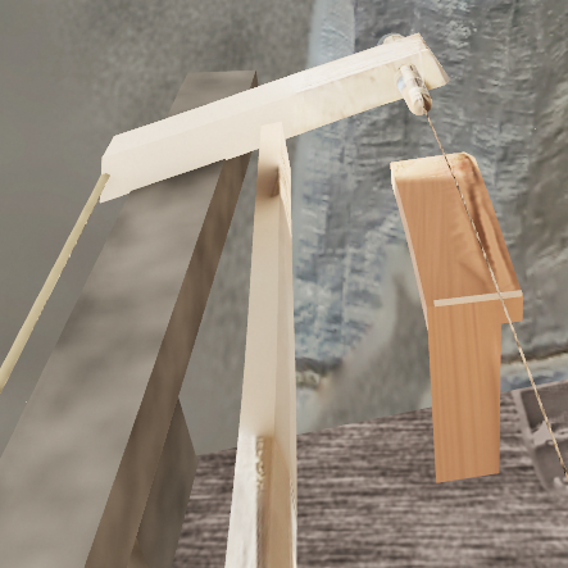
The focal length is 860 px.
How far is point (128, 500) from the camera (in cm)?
42.1
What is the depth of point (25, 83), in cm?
95.3
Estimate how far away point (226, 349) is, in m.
1.394
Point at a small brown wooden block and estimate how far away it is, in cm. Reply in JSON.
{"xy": [471, 298], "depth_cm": 46.5}
